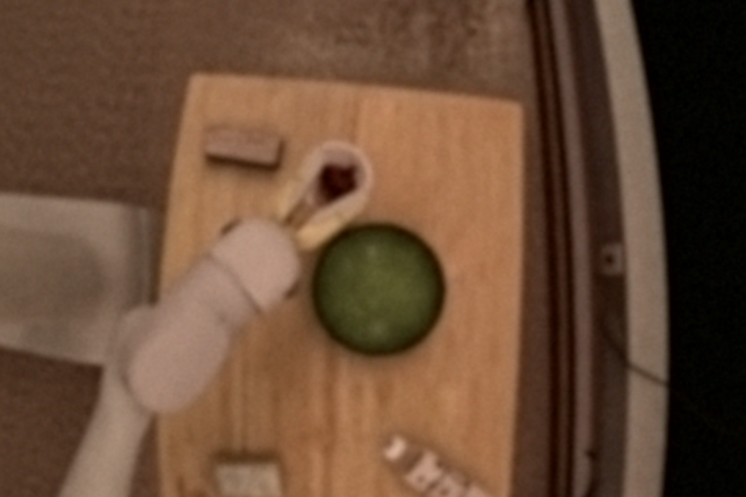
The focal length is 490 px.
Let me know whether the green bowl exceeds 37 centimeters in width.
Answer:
no
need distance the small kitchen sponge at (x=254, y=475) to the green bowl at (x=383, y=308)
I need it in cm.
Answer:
35.4
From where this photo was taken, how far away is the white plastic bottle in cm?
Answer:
66.6
